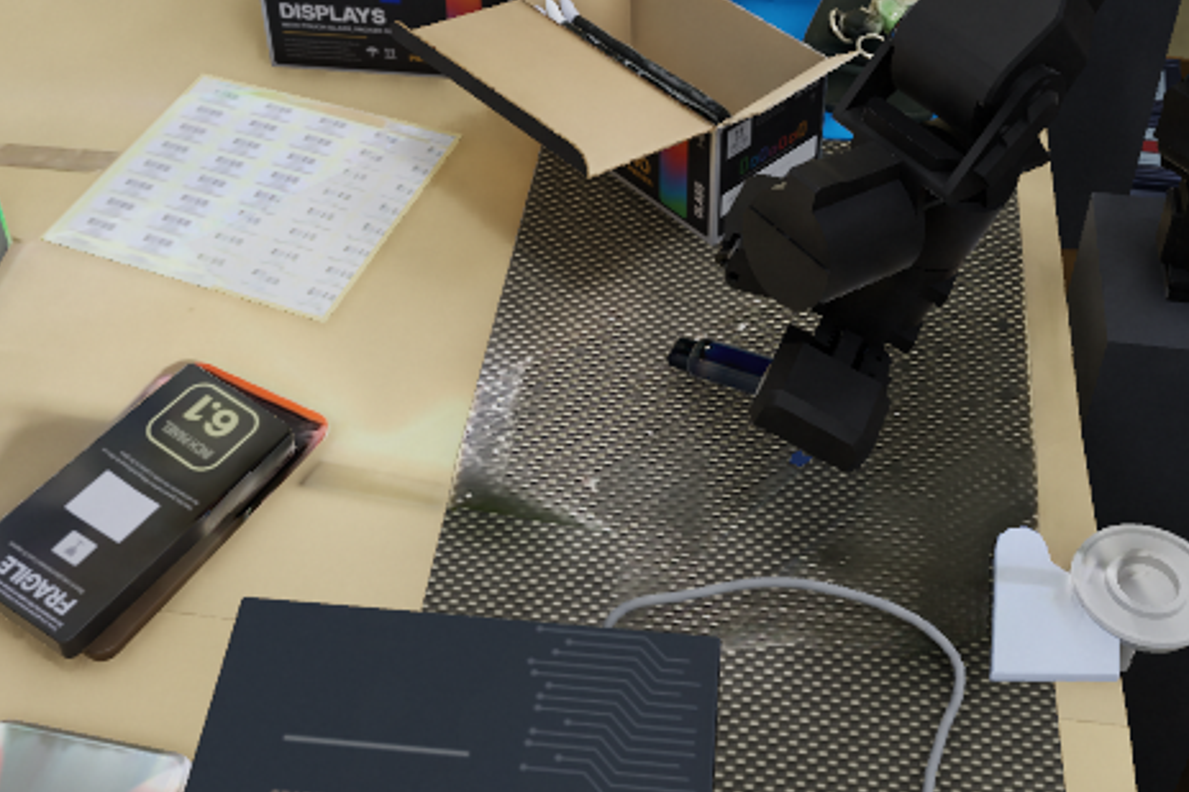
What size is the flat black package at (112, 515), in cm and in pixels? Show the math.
Actual span ≈ 17.4 cm
Opposite edges: (6, 617), (240, 395)
Apparent span = √((240 - 6)² + (617 - 395)²) = 323 px
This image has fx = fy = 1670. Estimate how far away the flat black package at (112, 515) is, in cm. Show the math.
Depth = focal length · actual span / apparent span = 1670 · 17.4 / 323 = 90.0 cm
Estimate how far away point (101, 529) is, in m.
0.881
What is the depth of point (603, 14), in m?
1.183
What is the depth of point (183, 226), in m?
1.096
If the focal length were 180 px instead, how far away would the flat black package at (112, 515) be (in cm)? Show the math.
Depth = focal length · actual span / apparent span = 180 · 17.4 / 323 = 9.7 cm
